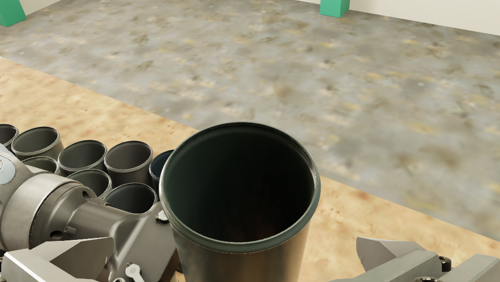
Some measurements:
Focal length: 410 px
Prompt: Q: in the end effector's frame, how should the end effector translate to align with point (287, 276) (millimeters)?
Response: Right: 29 mm; down: 37 mm.

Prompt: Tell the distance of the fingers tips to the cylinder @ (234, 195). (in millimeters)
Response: 120 mm.

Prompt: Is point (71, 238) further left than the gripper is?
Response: Yes.

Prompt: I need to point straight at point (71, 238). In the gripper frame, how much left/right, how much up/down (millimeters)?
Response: Left: 136 mm; down: 35 mm.

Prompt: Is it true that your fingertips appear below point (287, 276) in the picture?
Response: No.

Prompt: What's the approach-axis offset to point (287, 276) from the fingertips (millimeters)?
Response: 56 mm.

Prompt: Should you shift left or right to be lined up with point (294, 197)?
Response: Right.

